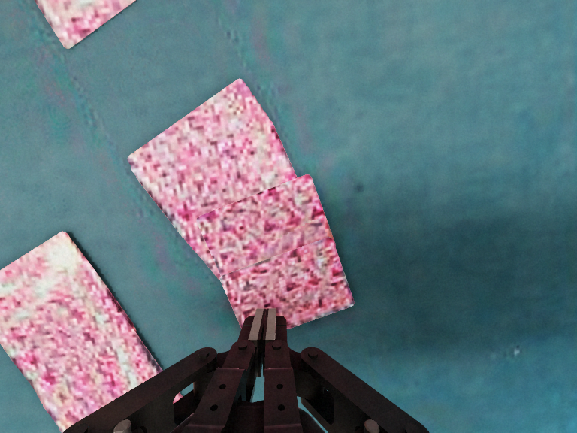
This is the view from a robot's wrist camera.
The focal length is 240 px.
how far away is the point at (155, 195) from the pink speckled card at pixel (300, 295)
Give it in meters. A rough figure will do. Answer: 0.13 meters
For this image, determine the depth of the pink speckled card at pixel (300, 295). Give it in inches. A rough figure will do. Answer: 7 inches
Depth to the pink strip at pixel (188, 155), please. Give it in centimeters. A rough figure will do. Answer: 16 centimeters
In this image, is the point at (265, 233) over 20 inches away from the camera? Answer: no
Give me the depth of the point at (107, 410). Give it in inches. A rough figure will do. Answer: 3 inches
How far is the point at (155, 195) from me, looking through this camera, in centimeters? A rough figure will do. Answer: 17 centimeters
